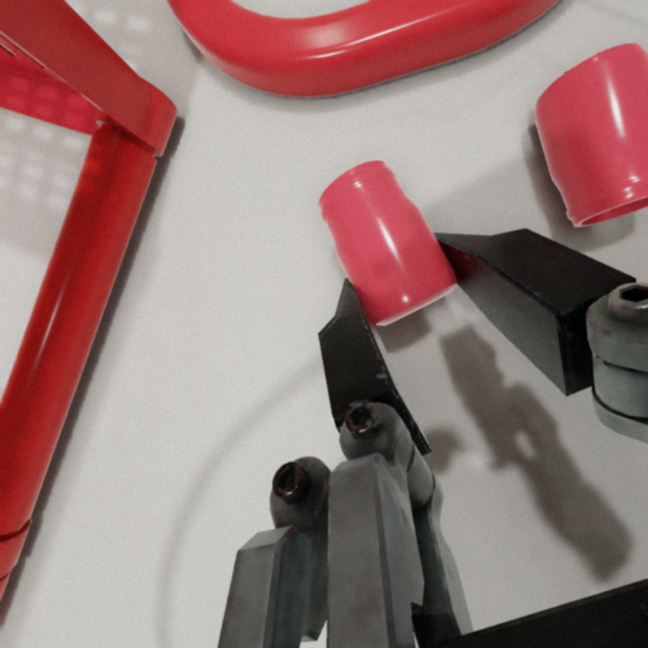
how far away is the red foot cap at (379, 249) from the camera in this shot
Use inches. Roughly is fine.
Answer: Maybe 3 in.
how far past pixel (351, 46) is pixel (120, 245), depth-wise
Use inches. Roughly is fine.
Answer: I'd say 1 in.
Which object lies further away from the lens, pixel (406, 57) or pixel (94, 298)?
Answer: I think pixel (94, 298).
